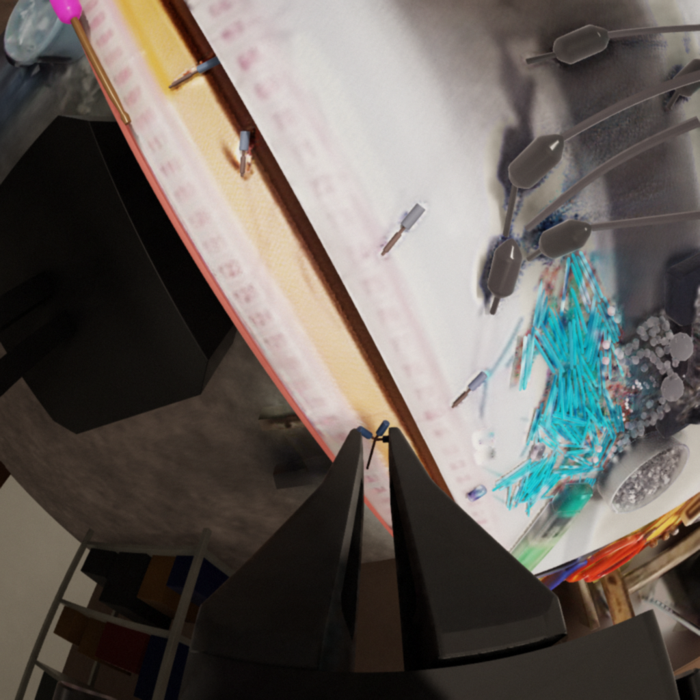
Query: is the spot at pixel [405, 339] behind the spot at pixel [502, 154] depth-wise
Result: yes
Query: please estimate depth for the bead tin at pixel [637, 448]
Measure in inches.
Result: 5
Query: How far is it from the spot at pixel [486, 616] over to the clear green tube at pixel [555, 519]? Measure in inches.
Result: 6
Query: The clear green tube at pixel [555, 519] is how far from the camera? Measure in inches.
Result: 6
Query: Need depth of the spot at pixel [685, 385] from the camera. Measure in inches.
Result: 4
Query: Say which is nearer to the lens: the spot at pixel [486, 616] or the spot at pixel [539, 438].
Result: spot at pixel [486, 616]
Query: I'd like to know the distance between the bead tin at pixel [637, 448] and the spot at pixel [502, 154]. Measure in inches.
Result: 6
